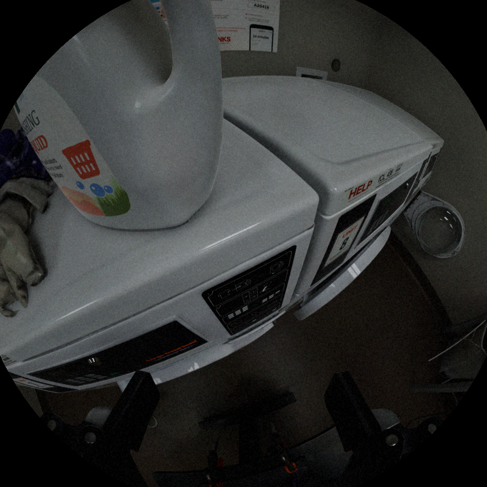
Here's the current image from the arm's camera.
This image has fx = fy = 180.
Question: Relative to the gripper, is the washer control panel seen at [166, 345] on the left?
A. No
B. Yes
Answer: B

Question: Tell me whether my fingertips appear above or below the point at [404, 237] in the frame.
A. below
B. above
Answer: A

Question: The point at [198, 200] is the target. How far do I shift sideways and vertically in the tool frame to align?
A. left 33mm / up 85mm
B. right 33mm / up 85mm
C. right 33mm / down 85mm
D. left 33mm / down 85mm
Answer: A

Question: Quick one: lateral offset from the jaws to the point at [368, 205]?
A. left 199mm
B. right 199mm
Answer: B

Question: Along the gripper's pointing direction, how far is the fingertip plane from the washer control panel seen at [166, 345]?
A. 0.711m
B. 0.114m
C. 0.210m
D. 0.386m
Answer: B

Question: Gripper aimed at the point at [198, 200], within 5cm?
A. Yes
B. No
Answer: B

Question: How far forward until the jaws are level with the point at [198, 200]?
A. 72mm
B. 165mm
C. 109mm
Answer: A

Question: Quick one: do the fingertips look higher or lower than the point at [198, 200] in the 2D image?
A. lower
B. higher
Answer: A

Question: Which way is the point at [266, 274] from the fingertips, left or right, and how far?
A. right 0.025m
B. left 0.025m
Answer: A

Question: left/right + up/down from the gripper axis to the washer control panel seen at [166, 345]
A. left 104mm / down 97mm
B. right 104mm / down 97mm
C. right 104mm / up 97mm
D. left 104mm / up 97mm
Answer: A

